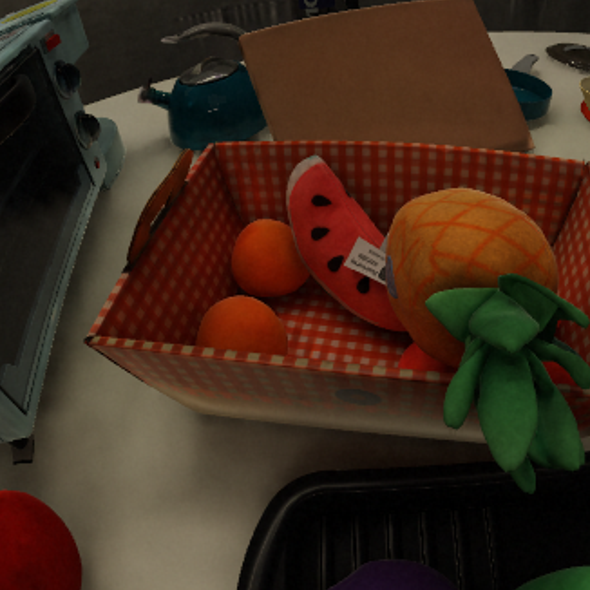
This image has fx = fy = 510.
closest to lens, the red plush toy near [24, 565] or the red watermelon plushie near [339, 225] ... the red plush toy
farther object (pixel [237, 362] | the pineapple plushie near [464, 308]) ... pixel [237, 362]
pixel [95, 266] depth (from camera) ... 44cm
estimated 3D distance, pixel [266, 294] to the red plush toy near [24, 565] ... 22cm
pixel [404, 578] distance from viewpoint ... 17cm
pixel [580, 113] distance from viewpoint ... 52cm
pixel [266, 294] range from camera ... 34cm
pixel [272, 180] distance to camera ... 35cm
